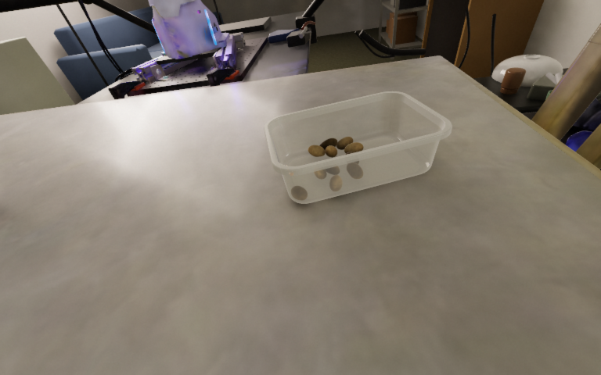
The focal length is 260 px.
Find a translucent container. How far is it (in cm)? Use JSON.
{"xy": [372, 119], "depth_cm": 28.9}
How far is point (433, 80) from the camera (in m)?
0.401
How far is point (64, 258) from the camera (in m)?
0.223
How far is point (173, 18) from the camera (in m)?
0.614
